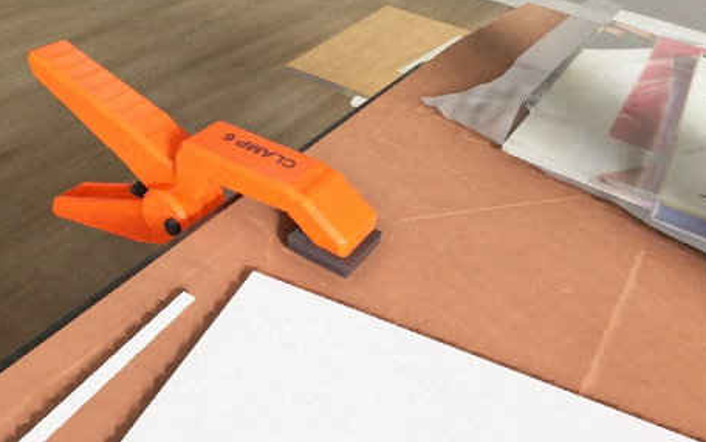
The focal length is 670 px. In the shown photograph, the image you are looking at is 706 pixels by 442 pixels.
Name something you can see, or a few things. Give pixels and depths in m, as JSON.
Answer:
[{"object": "orange spring clamp", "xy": [171, 193], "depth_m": 0.238}]

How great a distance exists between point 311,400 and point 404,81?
207mm

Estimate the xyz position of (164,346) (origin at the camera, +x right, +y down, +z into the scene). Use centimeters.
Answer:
(-5.2, 3.4, 18.3)

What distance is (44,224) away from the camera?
4.141 ft

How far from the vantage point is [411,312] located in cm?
20.8

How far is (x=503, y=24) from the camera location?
44.4cm

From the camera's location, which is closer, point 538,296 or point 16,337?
point 538,296

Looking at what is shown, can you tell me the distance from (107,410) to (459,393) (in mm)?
91

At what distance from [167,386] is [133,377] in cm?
1.1

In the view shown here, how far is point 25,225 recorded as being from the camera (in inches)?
49.24

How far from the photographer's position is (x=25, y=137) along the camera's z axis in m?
1.480

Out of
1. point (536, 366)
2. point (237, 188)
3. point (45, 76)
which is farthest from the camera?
point (45, 76)

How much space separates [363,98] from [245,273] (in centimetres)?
167.9

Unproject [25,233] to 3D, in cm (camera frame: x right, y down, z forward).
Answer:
(-61.9, 2.3, 123.4)

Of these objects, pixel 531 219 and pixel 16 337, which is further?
pixel 16 337

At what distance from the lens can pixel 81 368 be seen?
17.3cm

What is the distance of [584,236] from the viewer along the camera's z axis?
25.5cm

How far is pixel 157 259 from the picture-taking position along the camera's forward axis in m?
0.209
